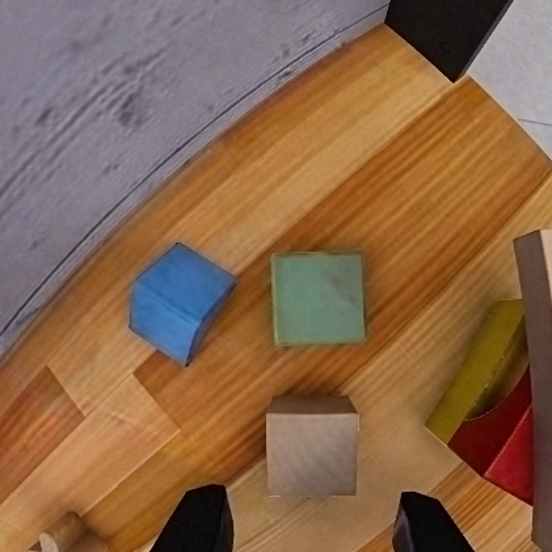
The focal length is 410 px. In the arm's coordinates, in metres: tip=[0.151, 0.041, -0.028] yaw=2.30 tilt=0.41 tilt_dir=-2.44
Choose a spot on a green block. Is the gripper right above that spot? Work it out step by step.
Green block: at (310, 314)
Where the gripper would land: (311, 467)
Offset right in the image ~ -0.001 m
Offset up in the image ~ 0.062 m
Image right, in the arm's axes = (cos(yaw), sin(yaw)) = (cos(2.30), sin(2.30)) = (-0.666, 0.746)
Image up, in the arm's axes = (-sin(yaw), cos(yaw)) = (-0.746, -0.666)
Move = offset right * image right + offset up * image up = -0.001 * (-0.666, 0.746) + 0.062 * (-0.746, -0.666) = (-0.046, -0.042) m
Target = tip + move = (0.151, 0.041) + (-0.046, -0.042) = (0.105, -0.001) m
Length of the move = sqrt((-0.046)**2 + (-0.042)**2) = 0.062 m
Lined up (within 0.02 m)? 0.062 >= 0.02, so no
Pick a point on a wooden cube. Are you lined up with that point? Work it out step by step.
Wooden cube: at (307, 437)
Where the gripper would land: (311, 467)
Offset right in the image ~ -0.003 m
Offset up in the image ~ 0.023 m
Image right, in the arm's axes = (cos(yaw), sin(yaw)) = (cos(2.30), sin(2.30)) = (-0.666, 0.746)
Image up, in the arm's axes = (-sin(yaw), cos(yaw)) = (-0.746, -0.666)
Move = offset right * image right + offset up * image up = -0.003 * (-0.666, 0.746) + 0.023 * (-0.746, -0.666) = (-0.015, -0.018) m
Target = tip + move = (0.151, 0.041) + (-0.015, -0.018) = (0.136, 0.023) m
Length of the move = sqrt((-0.015)**2 + (-0.018)**2) = 0.023 m
Lined up (within 0.02 m)? 0.023 >= 0.02, so no
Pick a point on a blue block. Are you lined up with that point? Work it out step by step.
Blue block: at (172, 281)
Where the gripper would land: (311, 467)
Offset right in the image ~ -0.050 m
Offset up in the image ~ 0.073 m
Image right, in the arm's axes = (cos(yaw), sin(yaw)) = (cos(2.30), sin(2.30)) = (-0.666, 0.746)
Image up, in the arm's axes = (-sin(yaw), cos(yaw)) = (-0.746, -0.666)
Move = offset right * image right + offset up * image up = -0.050 * (-0.666, 0.746) + 0.073 * (-0.746, -0.666) = (-0.021, -0.086) m
Target = tip + move = (0.151, 0.041) + (-0.021, -0.086) = (0.130, -0.045) m
Length of the move = sqrt((-0.021)**2 + (-0.086)**2) = 0.089 m
Lined up (within 0.02 m)? 0.089 >= 0.02, so no
